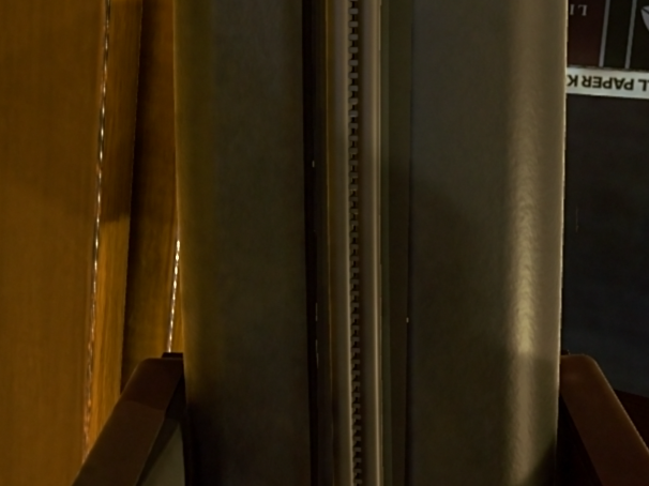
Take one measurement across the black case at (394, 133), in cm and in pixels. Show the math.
Real size ≈ 3.9 cm
Endpoints: (175, 133), (564, 133)
Size in the image = 564 − 175 = 389 px
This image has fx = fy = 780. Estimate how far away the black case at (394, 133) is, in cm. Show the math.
Distance = focal length × real size / size in the image = 780 × 3.9 / 389 = 7.8 cm
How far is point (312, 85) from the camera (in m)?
0.074
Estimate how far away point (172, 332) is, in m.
0.222
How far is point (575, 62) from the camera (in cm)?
31.6
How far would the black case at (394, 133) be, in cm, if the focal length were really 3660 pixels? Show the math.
Distance = focal length × real size / size in the image = 3660 × 3.9 / 389 = 36.7 cm
